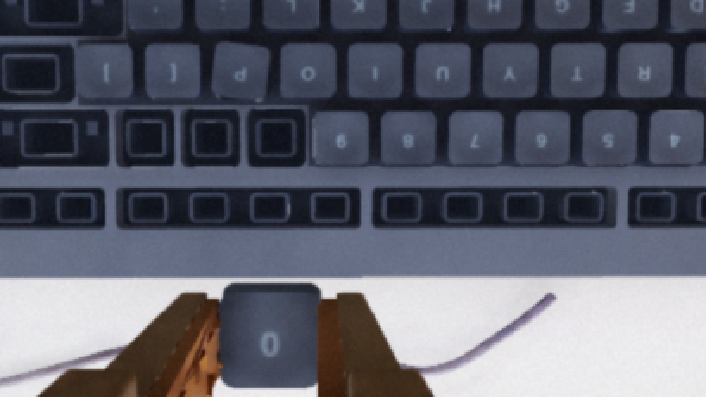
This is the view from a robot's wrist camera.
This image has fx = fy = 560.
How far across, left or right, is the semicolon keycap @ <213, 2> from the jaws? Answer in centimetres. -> About 2.2cm to the left.
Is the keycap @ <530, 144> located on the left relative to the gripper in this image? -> nope
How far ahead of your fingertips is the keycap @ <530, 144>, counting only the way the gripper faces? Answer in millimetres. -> Approx. 74mm.
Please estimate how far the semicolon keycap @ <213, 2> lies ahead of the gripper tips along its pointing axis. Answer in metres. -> Roughly 0.076m ahead of the tips.
